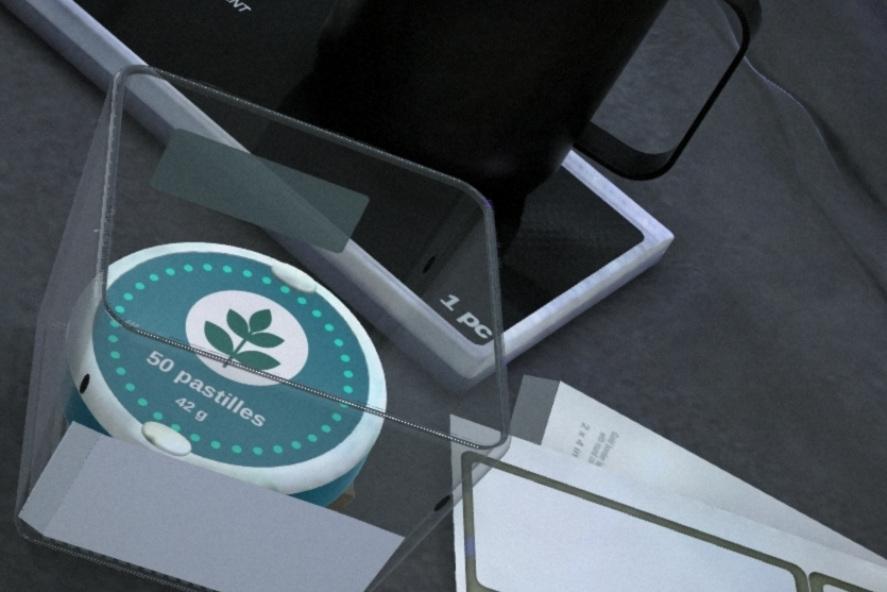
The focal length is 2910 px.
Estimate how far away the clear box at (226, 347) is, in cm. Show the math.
Real size ≈ 11.6 cm
Opposite edges: (46, 290), (510, 437)
Size in the image = sqrt((510 - 46)^2 + (437 - 290)^2) = 487 px
Distance = focal length * real size / size in the image = 2910 * 11.6 / 487 = 69.3 cm
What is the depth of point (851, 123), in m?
0.982
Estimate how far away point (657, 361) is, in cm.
84.2
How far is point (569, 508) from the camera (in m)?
0.765
